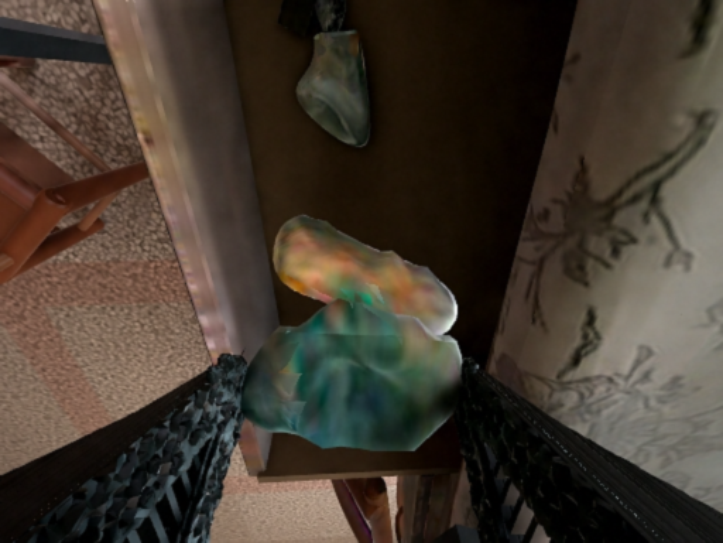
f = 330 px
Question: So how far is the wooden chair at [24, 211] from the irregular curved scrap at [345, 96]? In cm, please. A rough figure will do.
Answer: Roughly 73 cm in a straight line.

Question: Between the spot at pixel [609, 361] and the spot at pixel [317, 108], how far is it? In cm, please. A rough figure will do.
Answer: Roughly 27 cm.

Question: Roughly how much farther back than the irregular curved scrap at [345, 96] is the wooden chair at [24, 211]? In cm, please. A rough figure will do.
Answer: by 36 cm

